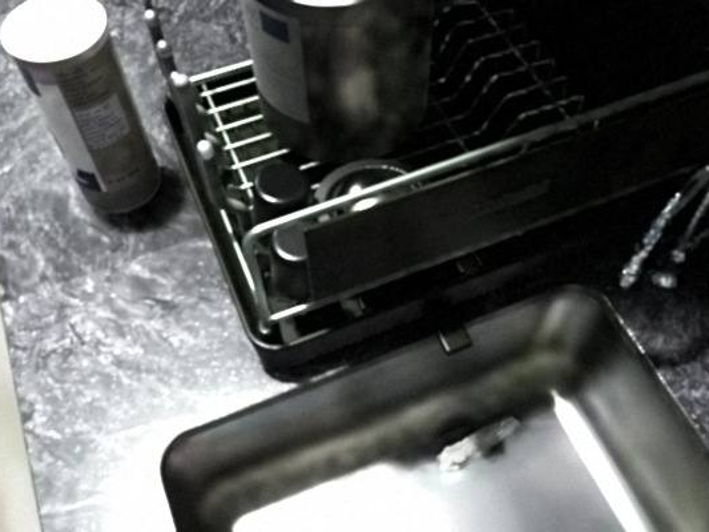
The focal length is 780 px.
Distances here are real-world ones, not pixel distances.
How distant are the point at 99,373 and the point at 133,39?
40.1cm

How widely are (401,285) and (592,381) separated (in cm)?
22.2

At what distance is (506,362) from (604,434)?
111mm

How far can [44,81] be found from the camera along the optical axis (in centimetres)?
58.1

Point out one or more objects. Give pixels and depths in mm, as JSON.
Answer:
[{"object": "crumpled grey scrap", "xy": [455, 458], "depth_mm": 717}, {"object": "canister", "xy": [121, 153], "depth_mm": 660}]

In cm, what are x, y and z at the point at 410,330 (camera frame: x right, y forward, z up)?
(4.6, 64.0, -5.3)

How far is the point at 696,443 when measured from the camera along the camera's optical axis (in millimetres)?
592

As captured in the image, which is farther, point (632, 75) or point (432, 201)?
point (632, 75)

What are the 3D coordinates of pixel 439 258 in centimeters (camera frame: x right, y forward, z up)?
(6.6, 59.9, 0.6)

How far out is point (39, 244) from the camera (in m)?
0.699

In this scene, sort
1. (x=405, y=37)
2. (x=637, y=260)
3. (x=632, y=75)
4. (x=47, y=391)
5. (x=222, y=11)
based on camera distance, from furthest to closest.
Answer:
(x=222, y=11) → (x=632, y=75) → (x=47, y=391) → (x=405, y=37) → (x=637, y=260)

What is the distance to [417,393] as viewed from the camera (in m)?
0.720

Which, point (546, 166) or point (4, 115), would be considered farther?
point (4, 115)

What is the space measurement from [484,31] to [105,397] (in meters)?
0.529

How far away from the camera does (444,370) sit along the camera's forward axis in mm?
704

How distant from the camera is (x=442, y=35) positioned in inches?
32.03

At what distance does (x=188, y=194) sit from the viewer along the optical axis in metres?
0.725

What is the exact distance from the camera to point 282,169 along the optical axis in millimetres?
584
